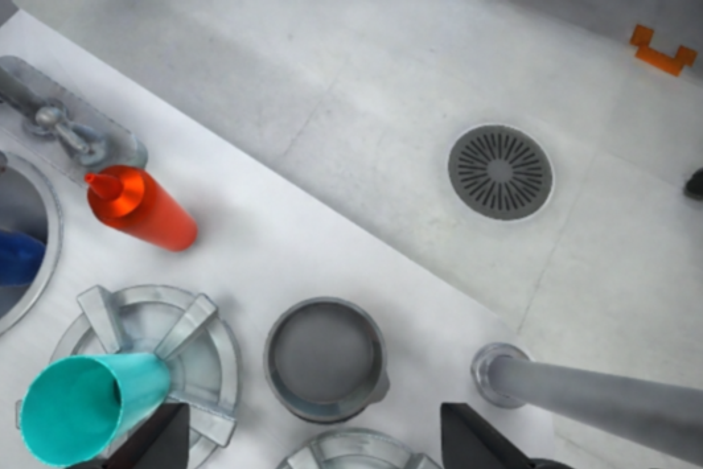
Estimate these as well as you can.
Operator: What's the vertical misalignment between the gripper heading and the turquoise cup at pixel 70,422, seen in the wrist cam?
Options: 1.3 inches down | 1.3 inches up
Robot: 1.3 inches down
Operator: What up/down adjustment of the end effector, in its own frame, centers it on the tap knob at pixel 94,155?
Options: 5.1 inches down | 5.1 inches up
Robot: 5.1 inches up
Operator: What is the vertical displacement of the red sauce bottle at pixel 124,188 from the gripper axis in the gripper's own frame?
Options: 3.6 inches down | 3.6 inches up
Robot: 3.6 inches up
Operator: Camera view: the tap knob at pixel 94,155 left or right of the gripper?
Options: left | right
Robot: left
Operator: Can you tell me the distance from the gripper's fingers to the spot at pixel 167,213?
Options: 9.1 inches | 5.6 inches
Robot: 5.6 inches
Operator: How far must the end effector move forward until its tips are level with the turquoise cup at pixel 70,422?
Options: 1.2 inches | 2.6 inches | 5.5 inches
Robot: 2.6 inches
